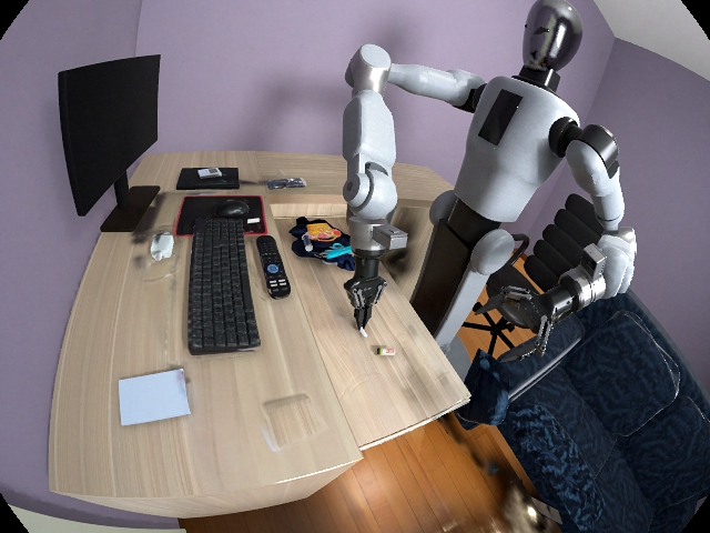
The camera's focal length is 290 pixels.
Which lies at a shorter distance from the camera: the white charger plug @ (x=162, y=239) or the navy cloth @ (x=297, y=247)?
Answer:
white charger plug
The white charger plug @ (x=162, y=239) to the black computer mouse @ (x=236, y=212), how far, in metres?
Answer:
0.216
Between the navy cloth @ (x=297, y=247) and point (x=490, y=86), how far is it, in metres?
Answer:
0.701
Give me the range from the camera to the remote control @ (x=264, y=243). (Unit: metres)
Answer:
0.639
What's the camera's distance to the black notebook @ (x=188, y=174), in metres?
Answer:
0.825
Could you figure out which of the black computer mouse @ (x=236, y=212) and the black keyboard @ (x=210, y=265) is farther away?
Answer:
black computer mouse
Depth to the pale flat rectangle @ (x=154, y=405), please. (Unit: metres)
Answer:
0.318
